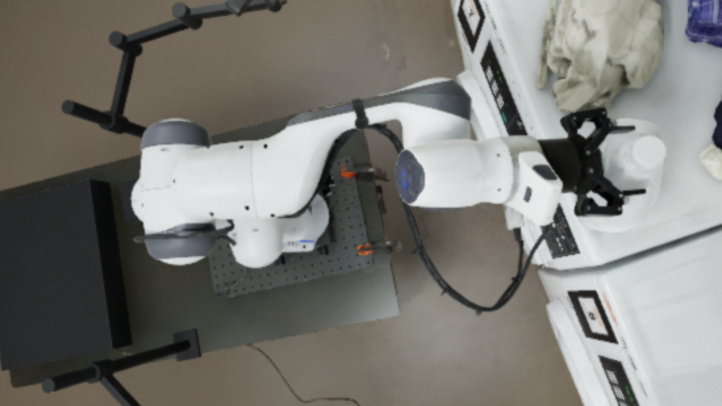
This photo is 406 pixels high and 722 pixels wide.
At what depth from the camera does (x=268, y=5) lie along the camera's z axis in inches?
47.08

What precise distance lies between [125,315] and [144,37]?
807mm

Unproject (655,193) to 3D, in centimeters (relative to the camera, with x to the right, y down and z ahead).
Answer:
(44.4, -1.4, 85.3)

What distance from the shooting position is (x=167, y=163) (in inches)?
32.93

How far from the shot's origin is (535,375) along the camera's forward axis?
211.9cm

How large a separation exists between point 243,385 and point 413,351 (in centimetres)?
72.1

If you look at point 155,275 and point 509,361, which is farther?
point 509,361

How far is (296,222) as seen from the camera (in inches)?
52.67

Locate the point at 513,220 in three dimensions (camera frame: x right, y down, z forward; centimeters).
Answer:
(21.9, 2.4, 82.0)

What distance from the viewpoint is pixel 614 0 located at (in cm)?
97.1

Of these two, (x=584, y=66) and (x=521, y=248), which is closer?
(x=521, y=248)

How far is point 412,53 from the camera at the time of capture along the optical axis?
2.34 m

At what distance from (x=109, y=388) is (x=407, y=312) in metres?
1.23

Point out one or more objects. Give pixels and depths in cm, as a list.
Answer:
- beige cloth [608, 49]: 98.8 cm

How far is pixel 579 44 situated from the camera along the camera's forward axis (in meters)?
1.00

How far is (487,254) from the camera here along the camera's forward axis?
219.8 centimetres

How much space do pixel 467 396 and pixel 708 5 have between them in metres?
1.65

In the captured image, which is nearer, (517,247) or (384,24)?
(517,247)
